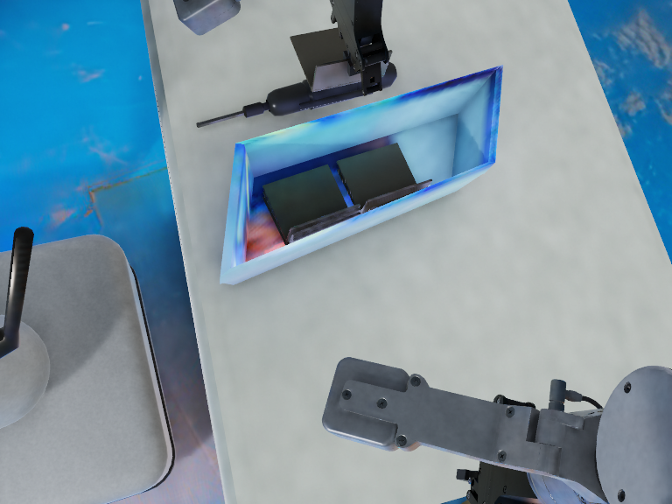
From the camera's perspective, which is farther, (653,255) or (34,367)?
(34,367)

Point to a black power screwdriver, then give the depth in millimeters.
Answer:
[298,99], 691 millimeters

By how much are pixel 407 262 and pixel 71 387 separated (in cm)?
68.0

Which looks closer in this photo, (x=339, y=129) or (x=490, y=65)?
(x=339, y=129)

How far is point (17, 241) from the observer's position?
0.337 m

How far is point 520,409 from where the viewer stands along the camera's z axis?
0.296 metres

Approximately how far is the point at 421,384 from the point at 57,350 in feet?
2.997

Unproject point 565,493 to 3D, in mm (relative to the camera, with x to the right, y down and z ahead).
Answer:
(114, 120, 302)

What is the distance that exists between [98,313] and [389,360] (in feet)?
2.152

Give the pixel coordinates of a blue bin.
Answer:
(436, 136)

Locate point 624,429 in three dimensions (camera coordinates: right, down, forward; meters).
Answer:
(0.112, 0.069, 0.237)

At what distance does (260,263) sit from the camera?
586 mm

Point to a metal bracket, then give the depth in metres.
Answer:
(300, 195), 0.672 metres

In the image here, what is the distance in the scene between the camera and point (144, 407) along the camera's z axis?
3.482 ft

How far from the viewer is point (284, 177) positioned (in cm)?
68.6

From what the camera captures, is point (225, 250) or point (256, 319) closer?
point (225, 250)

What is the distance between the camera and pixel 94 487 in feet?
3.300

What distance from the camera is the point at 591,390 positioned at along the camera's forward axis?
0.680 metres

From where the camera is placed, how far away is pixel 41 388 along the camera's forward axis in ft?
3.113

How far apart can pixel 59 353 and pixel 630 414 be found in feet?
3.348
